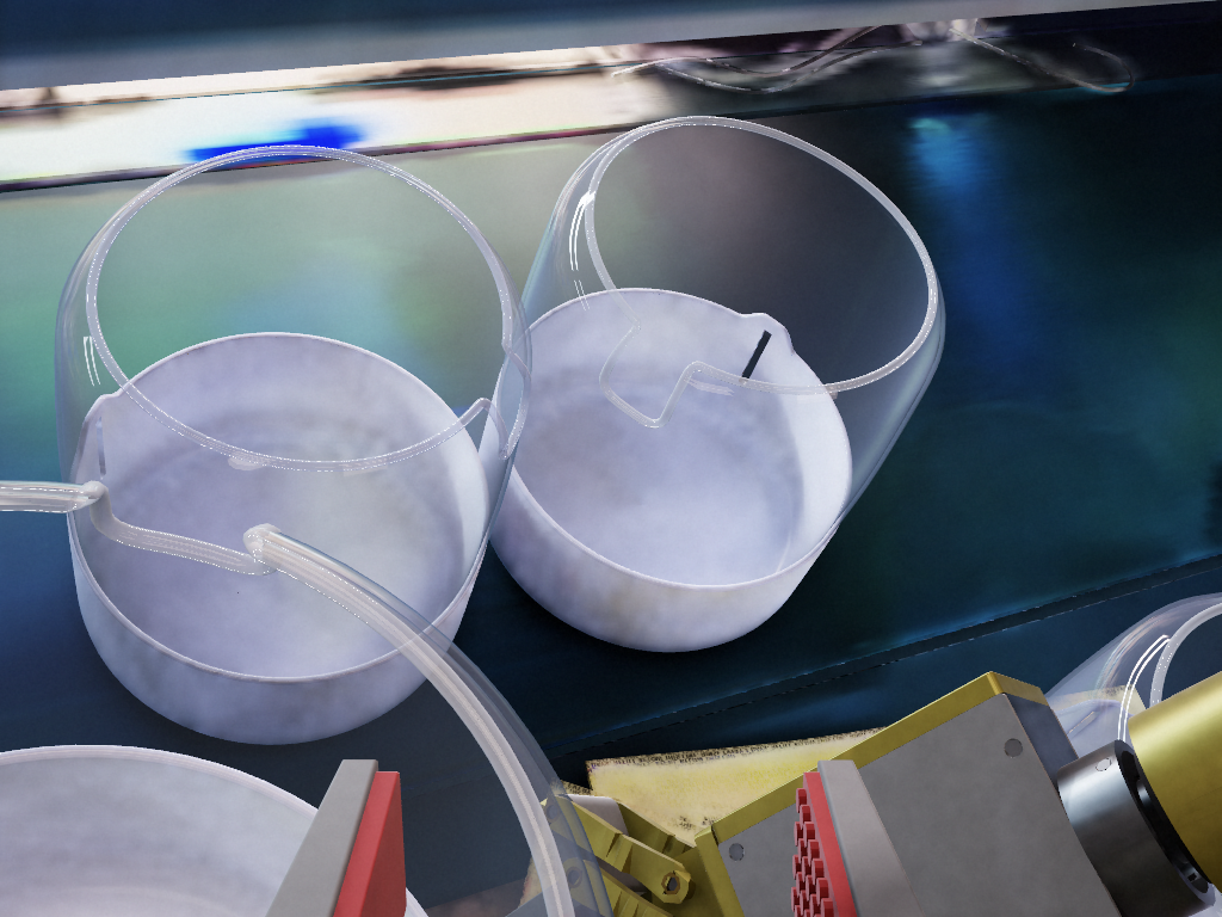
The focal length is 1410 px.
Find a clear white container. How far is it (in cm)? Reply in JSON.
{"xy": [623, 506], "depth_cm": 58.2}
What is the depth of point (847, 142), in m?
0.945
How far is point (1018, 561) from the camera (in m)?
0.771
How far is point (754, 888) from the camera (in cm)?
36.5
